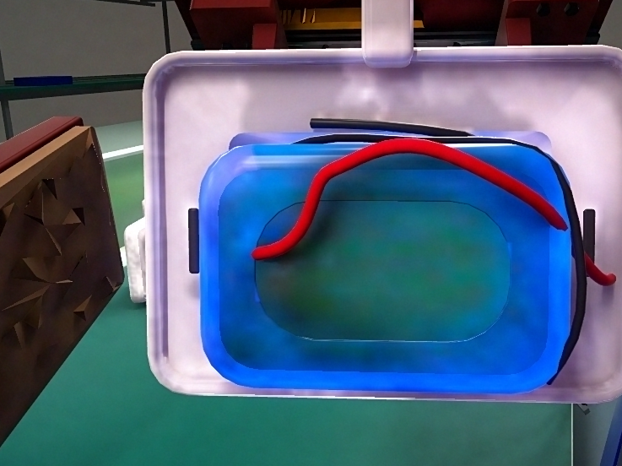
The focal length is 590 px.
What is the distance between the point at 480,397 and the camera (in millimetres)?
107

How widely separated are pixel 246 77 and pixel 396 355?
0.190ft

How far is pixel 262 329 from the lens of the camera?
0.091m

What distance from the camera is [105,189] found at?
0.254 feet

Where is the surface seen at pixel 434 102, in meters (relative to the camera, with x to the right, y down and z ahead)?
(0.023, -0.024, 0.106)

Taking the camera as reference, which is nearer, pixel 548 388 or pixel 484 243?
pixel 484 243

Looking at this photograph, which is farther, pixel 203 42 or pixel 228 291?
pixel 203 42

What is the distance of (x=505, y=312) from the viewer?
0.086m

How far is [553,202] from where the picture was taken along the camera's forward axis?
3.27 inches

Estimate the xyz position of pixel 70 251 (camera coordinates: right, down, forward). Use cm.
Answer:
(-2.7, 0.2, 6.9)

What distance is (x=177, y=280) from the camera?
0.116m

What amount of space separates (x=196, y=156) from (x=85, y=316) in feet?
0.157

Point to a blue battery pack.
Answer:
[294, 239]

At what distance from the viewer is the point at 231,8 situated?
0.176m

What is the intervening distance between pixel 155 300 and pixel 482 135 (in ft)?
0.228

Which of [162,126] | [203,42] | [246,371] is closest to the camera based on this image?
[246,371]

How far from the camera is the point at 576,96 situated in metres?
0.103
